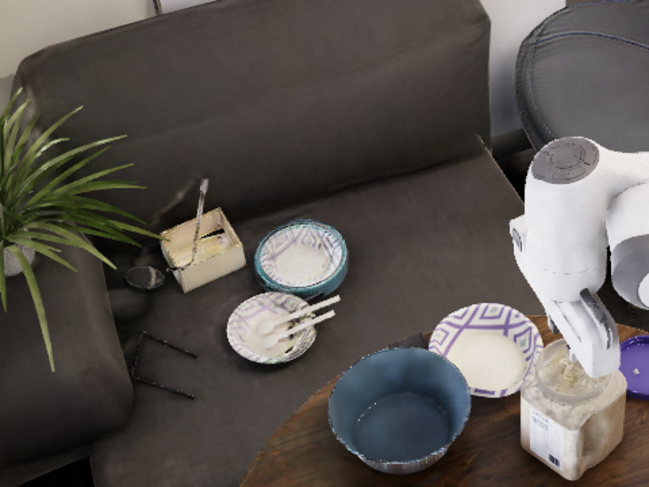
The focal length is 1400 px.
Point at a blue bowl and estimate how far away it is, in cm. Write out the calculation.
Pixel: (395, 409)
Opposite edges: (350, 367), (450, 444)
Size in pixels = √((450 − 350)² + (444 − 367)²) = 126 px
Physical size ≈ 15.7 cm
Depth = focal length × physical size ÷ size in pixels = 1400 × 15.7 ÷ 126 = 174.4 cm
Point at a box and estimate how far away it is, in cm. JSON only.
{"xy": [211, 260], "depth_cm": 275.7}
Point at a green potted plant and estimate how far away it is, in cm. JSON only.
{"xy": [23, 248], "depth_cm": 253.5}
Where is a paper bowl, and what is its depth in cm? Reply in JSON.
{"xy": [256, 305], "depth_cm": 271.1}
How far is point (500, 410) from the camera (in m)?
1.770
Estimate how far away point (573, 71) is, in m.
3.125
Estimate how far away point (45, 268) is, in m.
2.573
